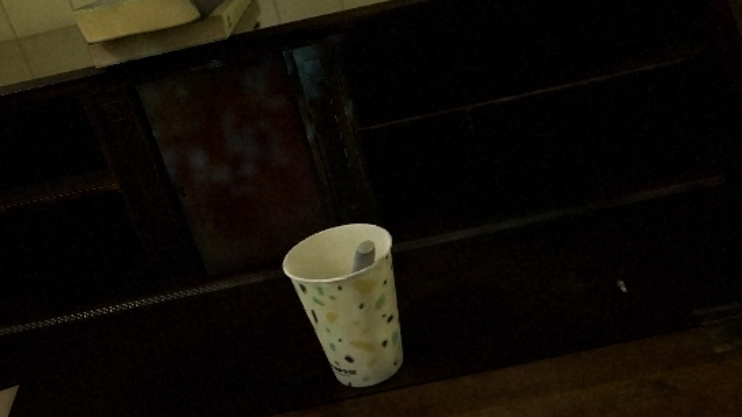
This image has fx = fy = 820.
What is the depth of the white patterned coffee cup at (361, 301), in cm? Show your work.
Actual size ≈ 13.0 cm
Edges: (325, 230), (396, 371)
Apparent size = √((396 − 325)² + (371 − 230)²) = 158 px
Distance = focal length × actual size ÷ apparent size = 820 × 13.0 ÷ 158 = 67.5 cm
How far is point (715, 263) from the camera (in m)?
0.72
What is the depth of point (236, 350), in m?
0.75
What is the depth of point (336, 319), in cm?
62.9
